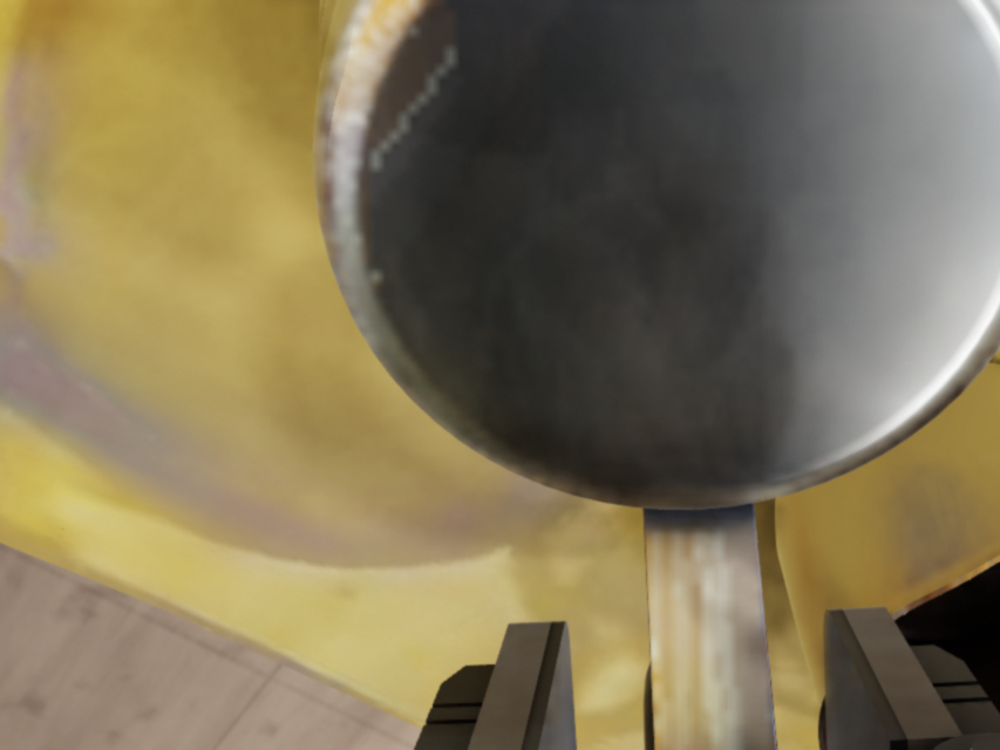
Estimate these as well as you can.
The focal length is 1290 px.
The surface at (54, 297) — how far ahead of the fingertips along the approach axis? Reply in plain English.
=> That'd be 4.8 in.
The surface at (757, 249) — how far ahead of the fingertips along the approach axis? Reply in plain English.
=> That'd be 0.4 in.
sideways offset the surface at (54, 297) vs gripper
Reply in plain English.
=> From here, 5.0 in to the left.
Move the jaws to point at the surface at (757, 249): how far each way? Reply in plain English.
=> 0.2 in to the right and 2.1 in up, then it's aligned.
